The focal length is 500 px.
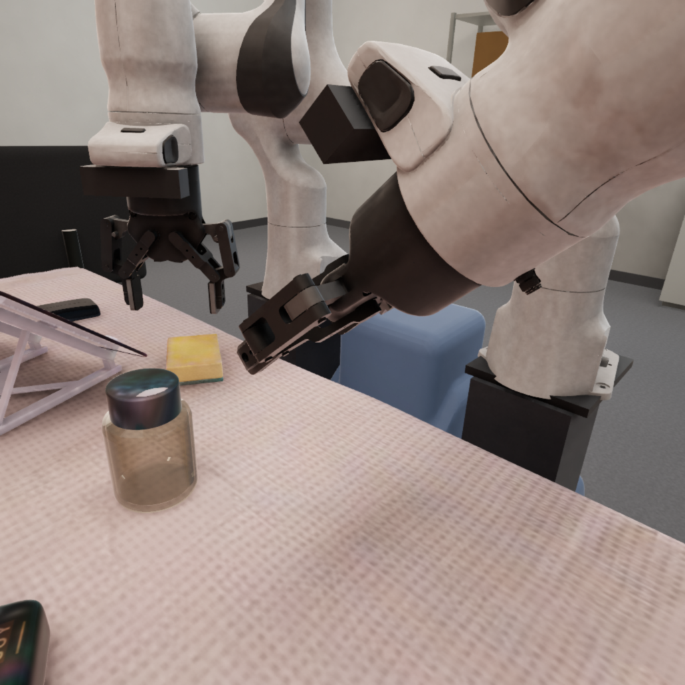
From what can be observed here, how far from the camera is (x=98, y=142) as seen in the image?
43.8 cm

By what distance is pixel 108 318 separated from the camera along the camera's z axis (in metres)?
0.87

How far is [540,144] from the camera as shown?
0.615 ft

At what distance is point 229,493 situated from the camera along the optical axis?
1.561ft

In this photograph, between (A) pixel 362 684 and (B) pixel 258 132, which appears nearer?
(A) pixel 362 684

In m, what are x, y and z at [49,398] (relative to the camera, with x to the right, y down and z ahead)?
(-0.349, 0.066, 0.601)

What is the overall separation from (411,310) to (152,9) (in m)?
0.38

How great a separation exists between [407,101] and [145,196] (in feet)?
1.04

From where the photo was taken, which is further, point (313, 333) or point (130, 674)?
point (130, 674)

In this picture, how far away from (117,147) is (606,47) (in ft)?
1.30

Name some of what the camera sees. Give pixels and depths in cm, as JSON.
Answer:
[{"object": "folding stand", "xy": [18, 323], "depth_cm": 54.1}, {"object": "yellow sponge", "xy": [198, 354], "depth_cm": 67.9}, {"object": "jar", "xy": [159, 483], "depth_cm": 43.6}]

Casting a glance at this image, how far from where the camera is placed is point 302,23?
536mm

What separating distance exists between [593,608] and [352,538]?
18.9cm

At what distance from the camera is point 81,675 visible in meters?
0.32

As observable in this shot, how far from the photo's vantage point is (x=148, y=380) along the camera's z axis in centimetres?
43.9

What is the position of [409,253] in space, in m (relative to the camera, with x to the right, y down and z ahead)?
(0.032, -0.043, 0.243)

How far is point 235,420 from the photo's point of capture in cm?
59.0

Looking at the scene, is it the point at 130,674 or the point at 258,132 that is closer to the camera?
the point at 130,674
